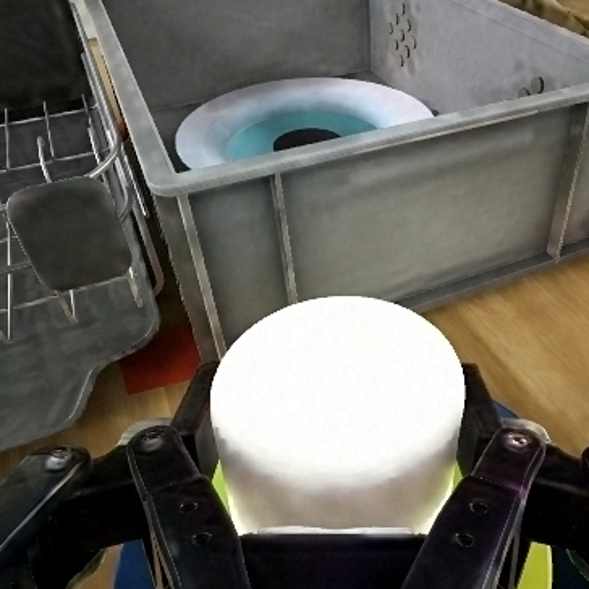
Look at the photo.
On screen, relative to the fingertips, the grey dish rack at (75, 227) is higher.
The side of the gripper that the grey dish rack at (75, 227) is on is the left.
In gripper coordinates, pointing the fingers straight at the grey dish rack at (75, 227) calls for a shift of 0.114 m left and 0.027 m up.
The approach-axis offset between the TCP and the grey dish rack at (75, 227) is 0.084 m.
